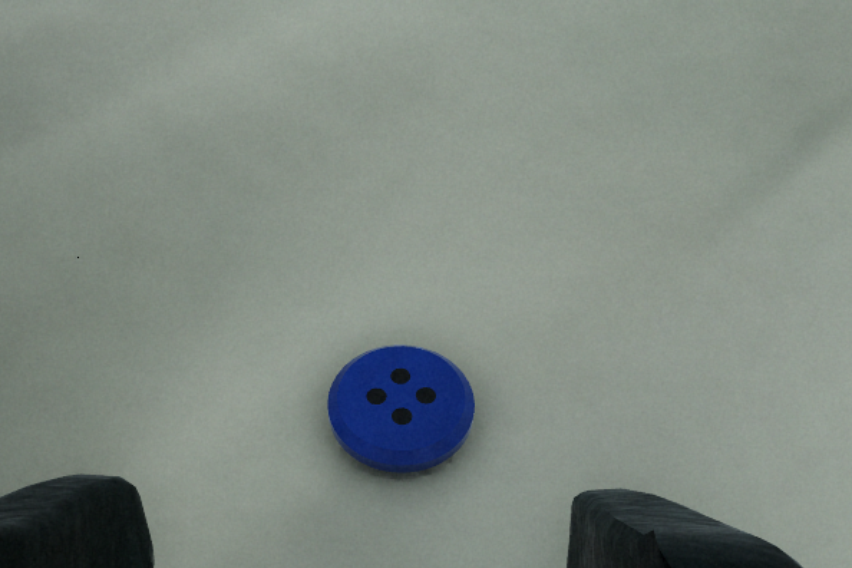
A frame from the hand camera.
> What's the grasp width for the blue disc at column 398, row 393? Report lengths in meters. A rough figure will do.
0.02
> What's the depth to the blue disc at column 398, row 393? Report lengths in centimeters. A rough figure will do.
13
